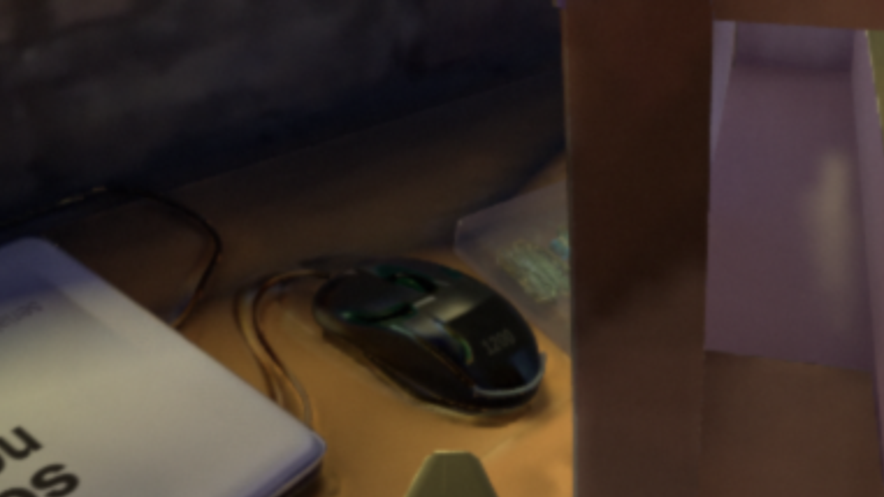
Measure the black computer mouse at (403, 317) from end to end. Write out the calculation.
True span ≈ 11.8 cm
Edges: (329, 280), (540, 386)
Span in pixels = √((540 - 329)² + (386 - 280)²) = 236 px
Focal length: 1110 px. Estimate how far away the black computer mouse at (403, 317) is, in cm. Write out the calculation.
Distance = focal length × true span / span in pixels = 1110 × 11.8 / 236 = 55.5 cm
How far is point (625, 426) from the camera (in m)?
0.116
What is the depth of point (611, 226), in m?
0.106
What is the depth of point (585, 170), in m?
0.104
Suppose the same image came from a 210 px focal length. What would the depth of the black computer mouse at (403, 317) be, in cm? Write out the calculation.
Distance = focal length × true span / span in pixels = 210 × 11.8 / 236 = 10.5 cm
